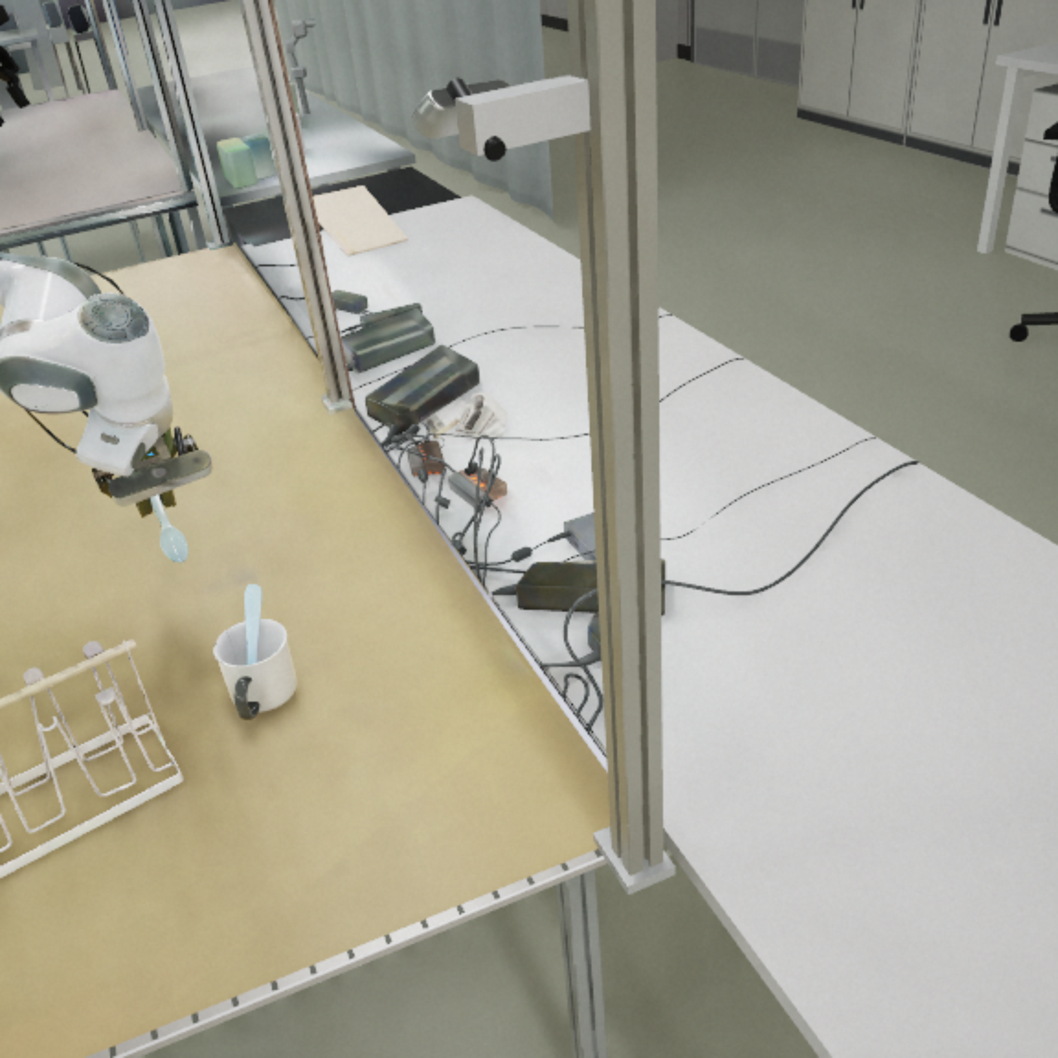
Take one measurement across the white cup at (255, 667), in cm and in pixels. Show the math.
Actual span ≈ 8.8 cm
Opposite edges: (224, 679), (290, 654)
Apparent span = √((290 - 224)² + (679 - 654)²) = 71 px
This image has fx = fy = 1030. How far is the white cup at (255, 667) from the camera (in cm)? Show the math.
Distance from the camera = focal length × actual span / apparent span = 1030 × 8.8 / 71 = 127.7 cm
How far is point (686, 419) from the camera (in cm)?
186.9
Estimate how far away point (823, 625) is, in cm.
136.9
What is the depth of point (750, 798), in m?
1.15
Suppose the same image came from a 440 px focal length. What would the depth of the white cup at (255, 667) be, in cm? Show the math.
Distance from the camera = focal length × actual span / apparent span = 440 × 8.8 / 71 = 54.5 cm
